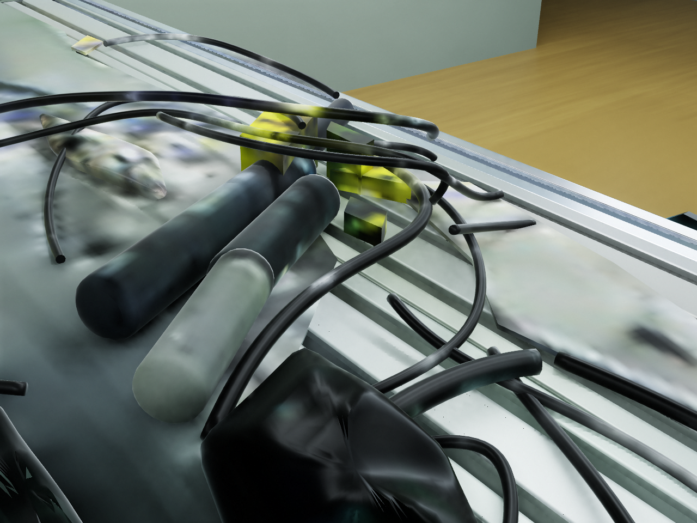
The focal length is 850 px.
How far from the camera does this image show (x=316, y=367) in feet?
0.806

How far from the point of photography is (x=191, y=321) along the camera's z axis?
0.825 ft

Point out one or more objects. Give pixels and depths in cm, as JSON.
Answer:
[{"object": "cylinder", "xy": [263, 212], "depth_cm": 34.4}]

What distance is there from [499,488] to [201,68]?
437 mm

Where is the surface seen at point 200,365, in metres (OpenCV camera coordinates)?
(-0.042, 0.029, 0.238)

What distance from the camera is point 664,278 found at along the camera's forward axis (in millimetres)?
344

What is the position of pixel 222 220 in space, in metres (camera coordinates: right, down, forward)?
(-0.050, -0.016, 0.341)

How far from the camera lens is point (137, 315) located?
0.291m

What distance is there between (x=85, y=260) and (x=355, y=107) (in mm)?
238

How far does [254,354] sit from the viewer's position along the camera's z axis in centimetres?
26.8

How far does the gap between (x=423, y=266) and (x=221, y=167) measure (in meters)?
0.143

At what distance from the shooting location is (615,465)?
0.815 ft

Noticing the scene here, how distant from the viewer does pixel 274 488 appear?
0.201 metres

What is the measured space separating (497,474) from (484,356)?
2.28 inches

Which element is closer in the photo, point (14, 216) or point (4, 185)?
point (14, 216)

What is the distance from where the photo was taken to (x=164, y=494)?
0.766 ft

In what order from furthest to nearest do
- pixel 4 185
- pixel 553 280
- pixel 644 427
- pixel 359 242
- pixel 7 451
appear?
pixel 4 185 > pixel 359 242 > pixel 553 280 > pixel 644 427 > pixel 7 451

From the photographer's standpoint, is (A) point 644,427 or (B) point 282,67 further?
(B) point 282,67
